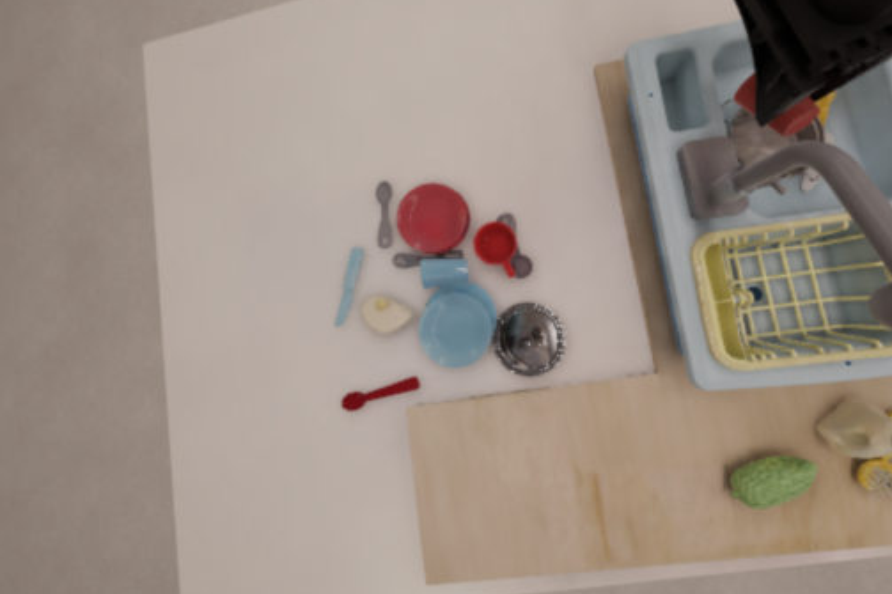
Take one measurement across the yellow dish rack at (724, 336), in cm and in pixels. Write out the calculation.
True size ≈ 14.0 cm
Edge pixels: (791, 221), (811, 363)
Apparent size = sqrt((811 - 791)^2 + (363 - 221)^2) = 143 px
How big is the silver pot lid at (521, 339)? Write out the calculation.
True size ≈ 9.7 cm
Edge pixels: (491, 339), (565, 339)
Apparent size = 565 - 491 = 74 px
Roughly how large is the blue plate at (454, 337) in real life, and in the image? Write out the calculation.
True size ≈ 10.0 cm
Edge pixels: (429, 356), (482, 303)
Apparent size = sqrt((482 - 429)^2 + (356 - 303)^2) = 75 px
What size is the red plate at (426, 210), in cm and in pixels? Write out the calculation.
True size ≈ 9.9 cm
Edge pixels: (431, 182), (431, 251)
Apparent size = 251 - 182 = 69 px
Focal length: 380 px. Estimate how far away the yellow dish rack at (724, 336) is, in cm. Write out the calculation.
Depth = focal length * true size / apparent size = 380 * 14.0 / 143 = 37.2 cm
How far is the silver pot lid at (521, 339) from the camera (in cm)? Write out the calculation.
Depth = focal length * true size / apparent size = 380 * 9.7 / 74 = 49.8 cm
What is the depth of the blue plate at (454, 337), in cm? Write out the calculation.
Depth = focal length * true size / apparent size = 380 * 10.0 / 75 = 50.7 cm
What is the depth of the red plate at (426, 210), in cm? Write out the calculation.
Depth = focal length * true size / apparent size = 380 * 9.9 / 69 = 54.5 cm
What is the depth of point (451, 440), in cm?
49.1
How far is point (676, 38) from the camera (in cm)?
42.8
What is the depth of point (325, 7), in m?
0.61
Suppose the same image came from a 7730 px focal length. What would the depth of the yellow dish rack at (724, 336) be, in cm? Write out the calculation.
Depth = focal length * true size / apparent size = 7730 * 14.0 / 143 = 756.8 cm
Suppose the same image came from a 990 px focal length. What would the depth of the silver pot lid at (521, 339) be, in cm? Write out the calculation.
Depth = focal length * true size / apparent size = 990 * 9.7 / 74 = 129.8 cm
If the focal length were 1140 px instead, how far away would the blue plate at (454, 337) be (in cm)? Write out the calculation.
Depth = focal length * true size / apparent size = 1140 * 10.0 / 75 = 152.0 cm
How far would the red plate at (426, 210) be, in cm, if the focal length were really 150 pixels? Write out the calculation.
Depth = focal length * true size / apparent size = 150 * 9.9 / 69 = 21.5 cm
